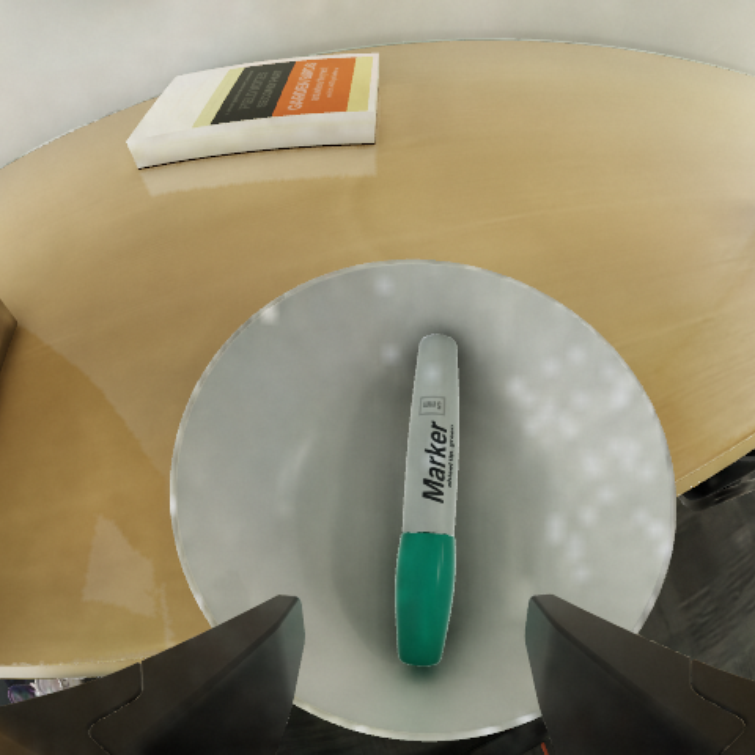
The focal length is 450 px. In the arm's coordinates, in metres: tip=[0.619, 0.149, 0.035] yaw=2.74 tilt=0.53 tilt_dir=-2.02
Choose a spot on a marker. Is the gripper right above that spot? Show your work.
Marker: pixel (439, 401)
Going straight down, the gripper lands at: (406, 609)
Offset right in the image ≈ 0.013 m
Offset up in the image ≈ 0.079 m
Image right, in the arm's axes = (cos(yaw), sin(yaw)) = (cos(2.74), sin(2.74)) = (-0.920, 0.391)
Image up, in the arm's axes = (-sin(yaw), cos(yaw)) = (-0.391, -0.920)
Move = offset right * image right + offset up * image up = 0.013 * (-0.920, 0.391) + 0.079 * (-0.391, -0.920) = (-0.043, -0.068) m
New position = tip + move = (0.619, 0.149) + (-0.043, -0.068) = (0.576, 0.081) m
Distance to move = sqrt((-0.043)^2 + (-0.068)^2) = 0.080 m
Lined up (within 0.02 m)? 0.080 >= 0.02, so no
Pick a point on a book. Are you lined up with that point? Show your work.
Book: pixel (291, 87)
Going straight down, the gripper lands at: (406, 609)
Offset right in the image ≈ -0.101 m
Offset up in the image ≈ 0.372 m
Image right, in the arm's axes = (cos(yaw), sin(yaw)) = (cos(2.74), sin(2.74)) = (-0.920, 0.391)
Image up, in the arm's axes = (-sin(yaw), cos(yaw)) = (-0.391, -0.920)
Move = offset right * image right + offset up * image up = -0.101 * (-0.920, 0.391) + 0.372 * (-0.391, -0.920) = (-0.053, -0.382) m
New position = tip + move = (0.619, 0.149) + (-0.053, -0.382) = (0.566, -0.233) m
Distance to move = sqrt((-0.053)^2 + (-0.382)^2) = 0.386 m
Lined up (within 0.02 m)? 0.386 >= 0.02, so no
